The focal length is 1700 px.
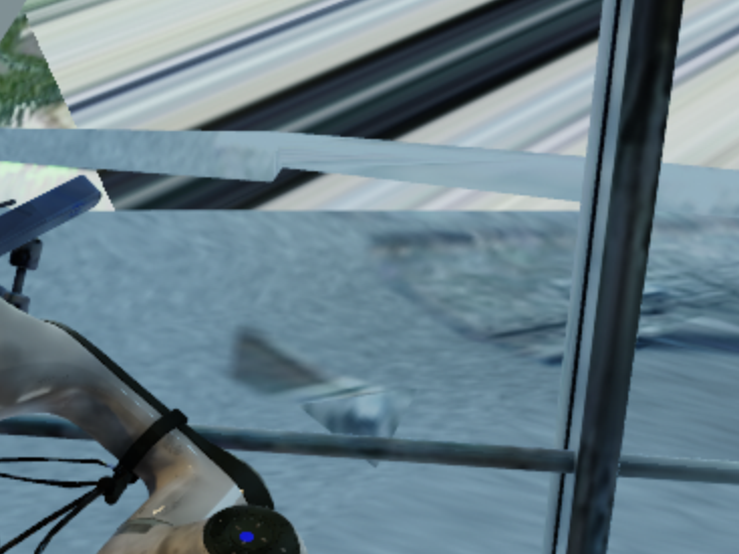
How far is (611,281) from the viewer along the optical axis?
7.293 ft

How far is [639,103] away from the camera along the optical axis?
209.2cm

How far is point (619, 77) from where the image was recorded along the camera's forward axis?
7.056ft

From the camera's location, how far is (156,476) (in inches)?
54.03

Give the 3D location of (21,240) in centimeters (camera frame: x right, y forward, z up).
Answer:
(-37.9, 191.2, 3.8)

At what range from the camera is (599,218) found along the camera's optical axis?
2.308 meters

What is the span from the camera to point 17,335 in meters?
1.282

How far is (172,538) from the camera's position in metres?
1.269

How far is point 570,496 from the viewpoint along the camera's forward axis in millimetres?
2451

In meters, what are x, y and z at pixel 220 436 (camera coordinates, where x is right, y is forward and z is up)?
(-0.212, 2.458, -0.228)

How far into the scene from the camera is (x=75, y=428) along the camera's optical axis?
8.099 ft

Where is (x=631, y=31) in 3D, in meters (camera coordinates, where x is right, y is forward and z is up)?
(0.315, 2.046, 0.295)
